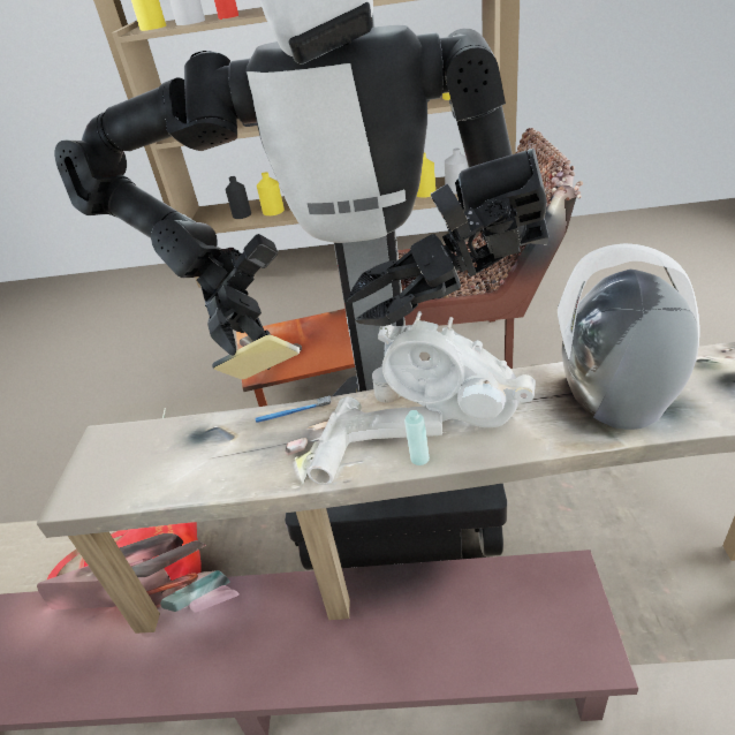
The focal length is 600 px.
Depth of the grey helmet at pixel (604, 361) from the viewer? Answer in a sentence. From the viewpoint of this photo, the grey helmet at pixel (604, 361) is 4 ft away.
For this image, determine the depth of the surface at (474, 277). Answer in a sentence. The scene depth at the surface at (474, 277) is 7 ft.
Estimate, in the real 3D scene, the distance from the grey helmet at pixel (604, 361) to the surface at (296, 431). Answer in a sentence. The surface at (296, 431) lies at a distance from the grey helmet at pixel (604, 361) of about 2 ft.
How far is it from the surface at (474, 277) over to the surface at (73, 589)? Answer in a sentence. The 3D distance between the surface at (474, 277) and the surface at (73, 589) comes to 5 ft.
